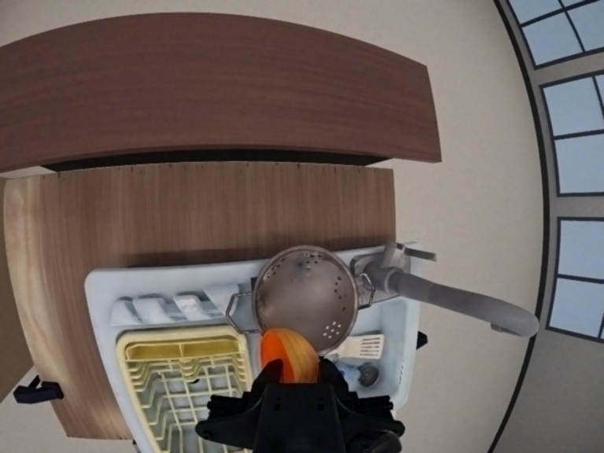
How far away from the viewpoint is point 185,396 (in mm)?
263

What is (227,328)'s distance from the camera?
0.744 feet

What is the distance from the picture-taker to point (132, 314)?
18.2cm

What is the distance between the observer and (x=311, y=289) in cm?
26.1

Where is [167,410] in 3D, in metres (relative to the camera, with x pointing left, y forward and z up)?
(0.168, 0.246, -0.230)

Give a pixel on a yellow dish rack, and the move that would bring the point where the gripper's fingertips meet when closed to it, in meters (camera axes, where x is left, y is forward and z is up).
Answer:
[194, 346], offset (0.108, 0.075, -0.023)

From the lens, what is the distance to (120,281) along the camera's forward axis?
0.633 ft

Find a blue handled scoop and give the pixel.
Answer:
(365, 376)

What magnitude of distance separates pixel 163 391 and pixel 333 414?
28.7 centimetres

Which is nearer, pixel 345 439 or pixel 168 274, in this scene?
pixel 345 439

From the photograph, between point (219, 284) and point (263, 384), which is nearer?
point (263, 384)

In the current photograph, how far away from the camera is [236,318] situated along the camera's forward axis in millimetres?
235

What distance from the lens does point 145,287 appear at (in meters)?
0.202

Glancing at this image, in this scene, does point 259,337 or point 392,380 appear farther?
point 392,380

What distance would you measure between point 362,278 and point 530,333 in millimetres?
178

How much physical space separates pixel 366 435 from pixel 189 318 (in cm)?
17.5

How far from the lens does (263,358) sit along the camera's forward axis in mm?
187

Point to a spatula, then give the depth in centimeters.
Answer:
(355, 351), 35.4 centimeters

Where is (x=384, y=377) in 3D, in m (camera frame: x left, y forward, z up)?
(-0.130, 0.360, -0.239)

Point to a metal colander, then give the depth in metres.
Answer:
(316,303), 0.259 metres

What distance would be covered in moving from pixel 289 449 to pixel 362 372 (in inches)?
13.43
